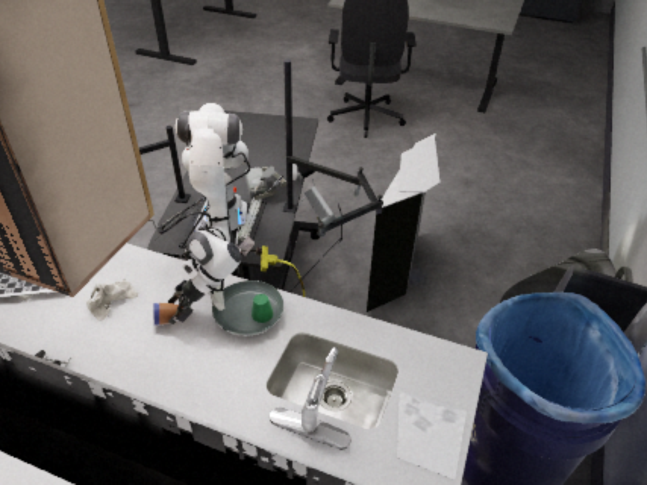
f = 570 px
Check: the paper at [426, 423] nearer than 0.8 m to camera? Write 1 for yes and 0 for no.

0

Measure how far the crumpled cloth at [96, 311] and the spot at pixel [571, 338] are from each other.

Looks like 1.78 m.

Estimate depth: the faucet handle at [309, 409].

Somewhere near 1.61 m.

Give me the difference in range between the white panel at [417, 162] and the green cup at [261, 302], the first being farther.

Estimated 1.00 m.

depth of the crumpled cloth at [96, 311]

Roughly 2.00 m from the viewpoint.

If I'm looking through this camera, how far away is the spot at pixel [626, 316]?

Somewhere near 2.27 m.

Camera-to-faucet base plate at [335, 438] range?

Somewhere near 1.64 m.

